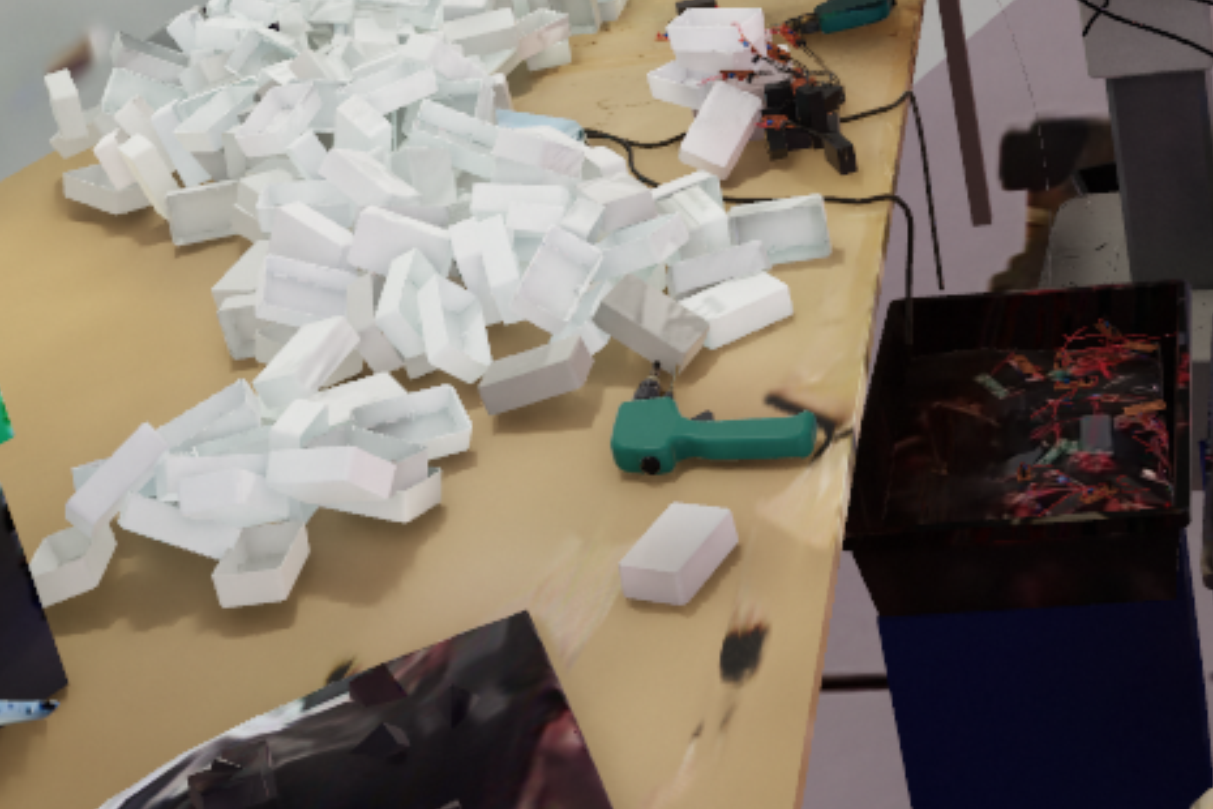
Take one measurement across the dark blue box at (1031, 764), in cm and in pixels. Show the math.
Actual size ≈ 29.5 cm
Edges: (907, 787), (1210, 732)
Size in pixels = √((1210 - 907)² + (787 - 732)²) = 308 px
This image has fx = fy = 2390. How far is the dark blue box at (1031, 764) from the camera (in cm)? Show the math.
Distance from the camera = focal length × actual size / size in pixels = 2390 × 29.5 / 308 = 228.9 cm
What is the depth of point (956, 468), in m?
2.380
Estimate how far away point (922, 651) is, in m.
2.248
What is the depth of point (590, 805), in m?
1.475
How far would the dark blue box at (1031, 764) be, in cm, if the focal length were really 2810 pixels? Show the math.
Distance from the camera = focal length × actual size / size in pixels = 2810 × 29.5 / 308 = 269.1 cm
